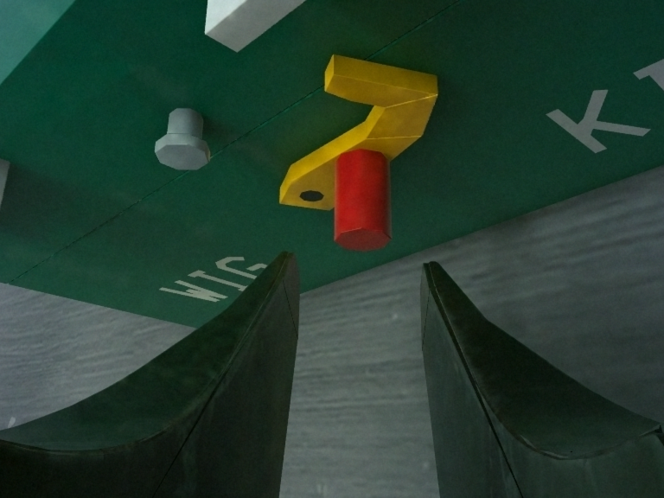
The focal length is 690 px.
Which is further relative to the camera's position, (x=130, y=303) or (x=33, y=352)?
(x=33, y=352)

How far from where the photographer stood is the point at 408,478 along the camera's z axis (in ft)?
0.674

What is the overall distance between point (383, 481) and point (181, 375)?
0.462ft

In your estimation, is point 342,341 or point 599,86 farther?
point 342,341

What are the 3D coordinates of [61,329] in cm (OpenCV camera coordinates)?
(-16.5, 4.9, 42.8)

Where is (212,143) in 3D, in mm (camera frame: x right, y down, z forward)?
(-29, -25, 166)

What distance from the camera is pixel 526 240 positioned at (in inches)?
7.80

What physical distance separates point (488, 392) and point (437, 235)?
0.137m

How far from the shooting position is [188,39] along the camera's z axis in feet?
0.432

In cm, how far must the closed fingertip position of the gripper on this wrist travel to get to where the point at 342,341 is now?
10.4

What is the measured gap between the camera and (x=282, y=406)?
0.131 metres

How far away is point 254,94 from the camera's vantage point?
148 mm

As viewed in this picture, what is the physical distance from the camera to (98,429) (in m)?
0.068

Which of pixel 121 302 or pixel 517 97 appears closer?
pixel 517 97

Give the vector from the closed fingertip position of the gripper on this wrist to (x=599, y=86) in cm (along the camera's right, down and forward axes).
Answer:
(5.2, -3.6, 0.0)

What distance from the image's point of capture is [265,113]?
0.506 feet

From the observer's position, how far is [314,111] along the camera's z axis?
0.153m

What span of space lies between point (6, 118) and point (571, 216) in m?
0.145

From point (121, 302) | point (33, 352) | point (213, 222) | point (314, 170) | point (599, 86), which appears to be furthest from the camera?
point (33, 352)

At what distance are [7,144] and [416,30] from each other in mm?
103

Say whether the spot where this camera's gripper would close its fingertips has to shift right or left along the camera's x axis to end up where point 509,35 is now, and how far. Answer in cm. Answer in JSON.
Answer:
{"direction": "right", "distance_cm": 2.9}

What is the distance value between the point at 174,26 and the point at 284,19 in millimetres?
21

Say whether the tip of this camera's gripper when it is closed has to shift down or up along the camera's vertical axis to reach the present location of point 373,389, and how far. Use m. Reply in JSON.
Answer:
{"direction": "down", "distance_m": 0.044}

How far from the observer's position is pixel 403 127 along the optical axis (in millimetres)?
148

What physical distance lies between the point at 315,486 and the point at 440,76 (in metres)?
0.151

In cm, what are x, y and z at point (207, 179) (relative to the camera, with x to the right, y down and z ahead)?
(-3.3, -1.8, 18.3)

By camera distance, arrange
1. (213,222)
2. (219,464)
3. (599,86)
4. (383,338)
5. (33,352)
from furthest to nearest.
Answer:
(33,352), (383,338), (213,222), (599,86), (219,464)
